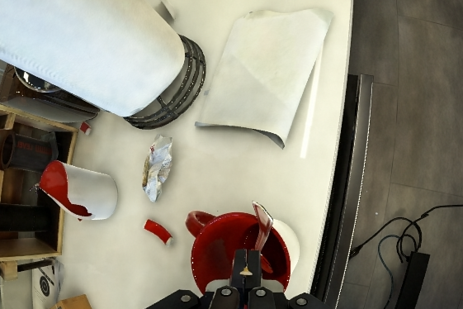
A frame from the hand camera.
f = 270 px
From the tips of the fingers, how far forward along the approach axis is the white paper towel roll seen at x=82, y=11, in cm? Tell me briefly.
7.7 centimeters along the approach axis.
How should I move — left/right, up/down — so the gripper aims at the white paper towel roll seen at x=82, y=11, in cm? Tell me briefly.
Approximately 15.8 centimeters left and 19.5 centimeters up.
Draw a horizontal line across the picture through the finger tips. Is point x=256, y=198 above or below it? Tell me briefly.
In the picture, point x=256, y=198 is above the finger tips.
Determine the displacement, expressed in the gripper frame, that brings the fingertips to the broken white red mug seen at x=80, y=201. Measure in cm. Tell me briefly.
Shift 24.4 centimeters left, 2.2 centimeters down and 15.2 centimeters forward.
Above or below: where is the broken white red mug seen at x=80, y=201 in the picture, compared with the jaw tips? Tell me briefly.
The broken white red mug seen at x=80, y=201 appears above the jaw tips in the picture.
